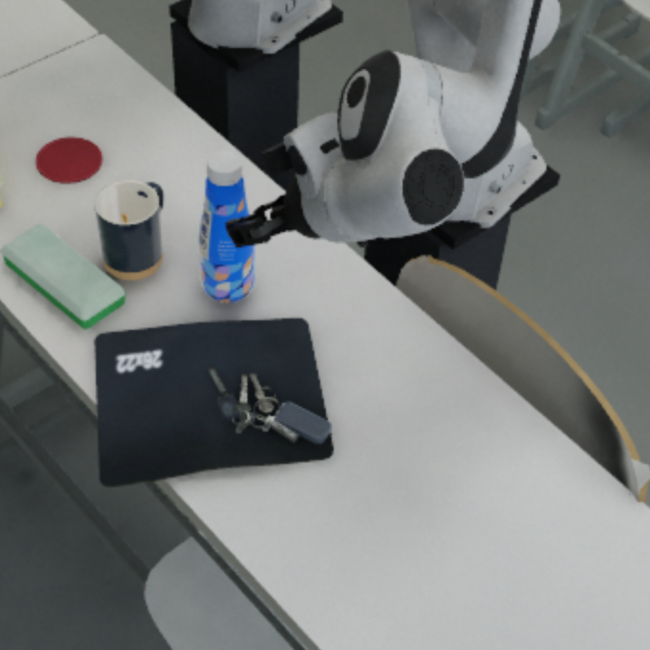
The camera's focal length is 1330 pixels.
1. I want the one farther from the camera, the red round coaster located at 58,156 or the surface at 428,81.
the red round coaster located at 58,156
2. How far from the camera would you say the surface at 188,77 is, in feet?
approx. 6.8 feet
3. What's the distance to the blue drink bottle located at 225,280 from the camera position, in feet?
approx. 5.4 feet
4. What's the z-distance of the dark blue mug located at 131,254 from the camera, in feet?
approx. 5.4 feet
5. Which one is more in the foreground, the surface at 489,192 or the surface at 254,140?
the surface at 489,192
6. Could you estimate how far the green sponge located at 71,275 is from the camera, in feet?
approx. 5.4 feet
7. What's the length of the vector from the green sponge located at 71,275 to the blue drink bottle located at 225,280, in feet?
approx. 0.6 feet
